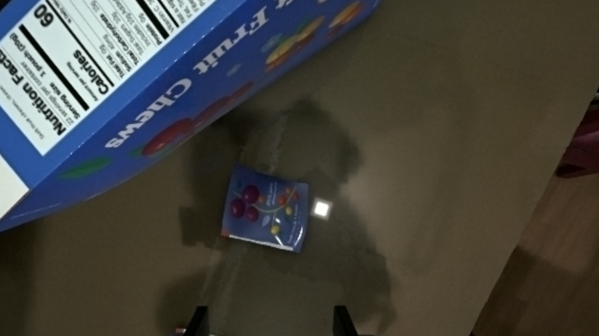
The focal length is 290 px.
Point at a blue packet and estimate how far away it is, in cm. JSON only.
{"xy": [265, 203], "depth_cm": 27.2}
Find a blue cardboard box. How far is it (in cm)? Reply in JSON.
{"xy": [153, 39], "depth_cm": 10.3}
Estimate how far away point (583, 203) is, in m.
1.130
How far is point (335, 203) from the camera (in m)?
0.281
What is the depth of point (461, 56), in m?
0.248
